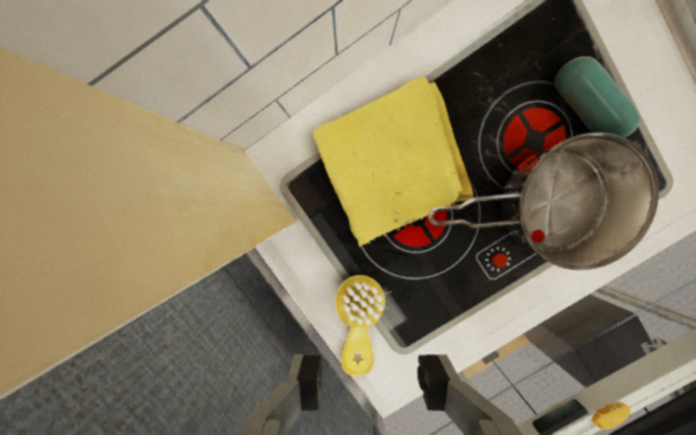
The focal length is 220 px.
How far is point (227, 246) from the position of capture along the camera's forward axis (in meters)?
0.089

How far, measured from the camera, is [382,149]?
6.81 inches

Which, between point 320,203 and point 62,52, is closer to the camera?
point 62,52

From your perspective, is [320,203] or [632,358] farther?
[632,358]

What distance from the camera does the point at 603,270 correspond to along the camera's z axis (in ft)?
0.644

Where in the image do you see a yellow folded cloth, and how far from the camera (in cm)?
(423, 163), 17.4 cm

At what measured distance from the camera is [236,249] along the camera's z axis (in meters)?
0.093

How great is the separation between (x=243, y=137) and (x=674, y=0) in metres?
0.343

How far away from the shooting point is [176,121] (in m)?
0.109

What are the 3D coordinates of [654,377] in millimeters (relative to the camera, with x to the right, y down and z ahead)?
(291, 153, 208)

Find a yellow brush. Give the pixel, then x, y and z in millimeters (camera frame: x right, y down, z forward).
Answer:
(356, 312), at (7, 78, 178)

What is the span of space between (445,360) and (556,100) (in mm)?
214

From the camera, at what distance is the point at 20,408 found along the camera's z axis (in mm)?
98

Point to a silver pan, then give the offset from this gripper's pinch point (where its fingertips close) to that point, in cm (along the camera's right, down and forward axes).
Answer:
(576, 200), offset (17.9, -9.5, 6.0)

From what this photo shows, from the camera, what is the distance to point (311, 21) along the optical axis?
10.5cm

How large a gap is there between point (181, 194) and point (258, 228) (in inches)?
1.76

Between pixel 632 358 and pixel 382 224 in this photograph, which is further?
pixel 632 358

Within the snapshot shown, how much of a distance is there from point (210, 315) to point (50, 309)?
0.206m

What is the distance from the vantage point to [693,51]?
0.561 feet

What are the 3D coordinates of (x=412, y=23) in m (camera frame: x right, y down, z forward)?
(0.049, -0.147, 0.166)
